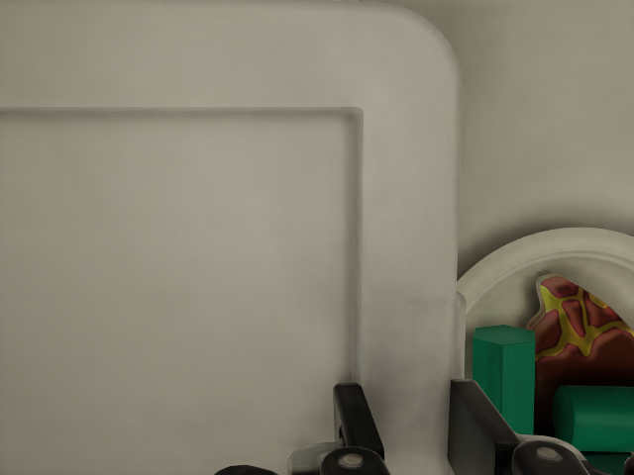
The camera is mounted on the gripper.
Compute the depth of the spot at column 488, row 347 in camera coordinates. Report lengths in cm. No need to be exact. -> Somewhere near 30 centimetres.
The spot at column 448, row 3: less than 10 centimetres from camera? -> no
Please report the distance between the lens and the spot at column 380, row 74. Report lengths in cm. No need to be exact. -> Somewhere near 15 centimetres.
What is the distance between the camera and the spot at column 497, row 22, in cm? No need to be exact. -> Estimated at 30 centimetres.
